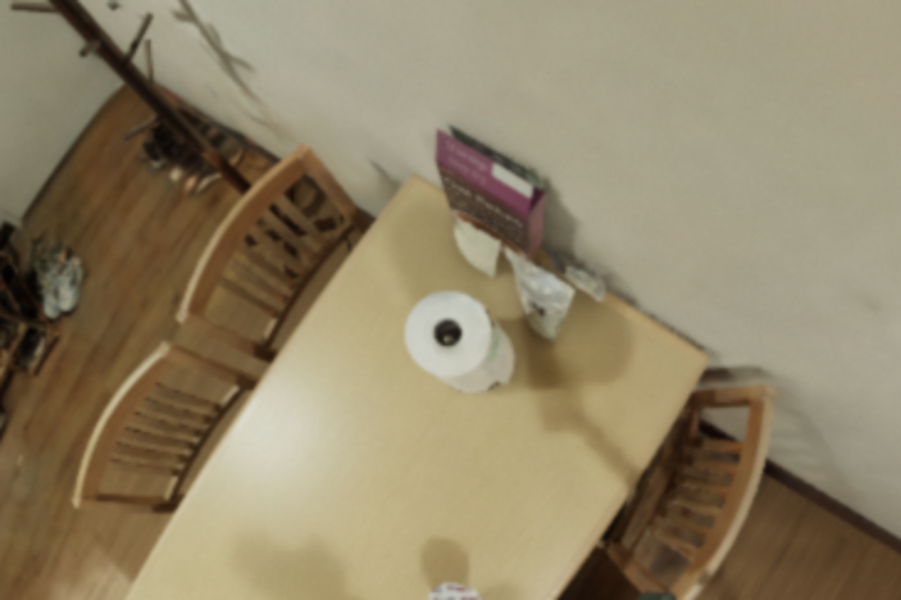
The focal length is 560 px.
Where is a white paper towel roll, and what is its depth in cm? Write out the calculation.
Pixel: (489, 351)
Edge pixels: (432, 375), (490, 316)
Size in pixels = sqrt((490 - 432)^2 + (375 - 316)^2) = 83 px
Actual size: about 12.3 cm
Depth = focal length * actual size / size in pixels = 560 * 12.3 / 83 = 83.0 cm
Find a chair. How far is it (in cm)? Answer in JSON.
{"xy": [114, 428], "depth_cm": 101.3}
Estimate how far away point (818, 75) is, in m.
0.380
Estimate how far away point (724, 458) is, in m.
1.726
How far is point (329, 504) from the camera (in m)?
1.029
